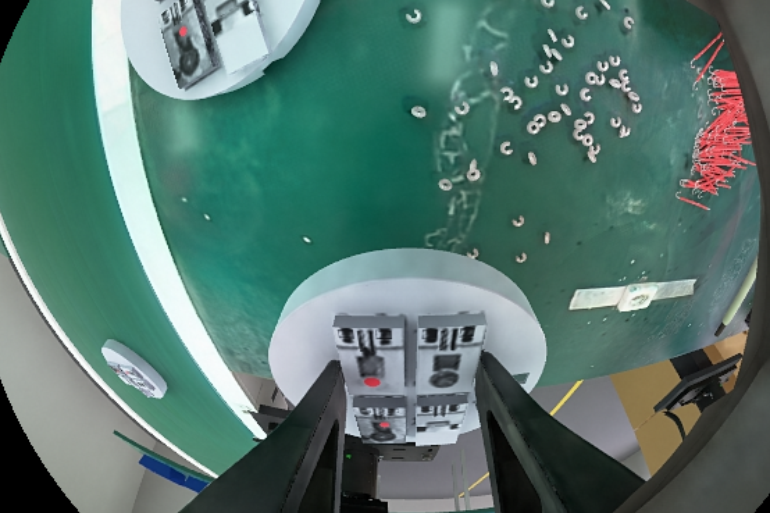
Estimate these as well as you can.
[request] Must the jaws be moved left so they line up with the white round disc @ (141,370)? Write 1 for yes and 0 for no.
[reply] 1
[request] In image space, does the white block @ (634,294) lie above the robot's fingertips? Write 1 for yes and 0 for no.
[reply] 1
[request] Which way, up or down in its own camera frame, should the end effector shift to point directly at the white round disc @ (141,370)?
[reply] Down
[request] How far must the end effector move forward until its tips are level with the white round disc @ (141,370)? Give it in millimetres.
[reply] 79mm
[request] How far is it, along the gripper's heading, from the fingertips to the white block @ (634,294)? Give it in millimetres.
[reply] 64mm
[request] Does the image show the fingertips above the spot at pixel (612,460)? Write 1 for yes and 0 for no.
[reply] 1
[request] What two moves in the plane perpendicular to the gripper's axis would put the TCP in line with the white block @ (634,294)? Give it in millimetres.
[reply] Right 157mm, then down 34mm
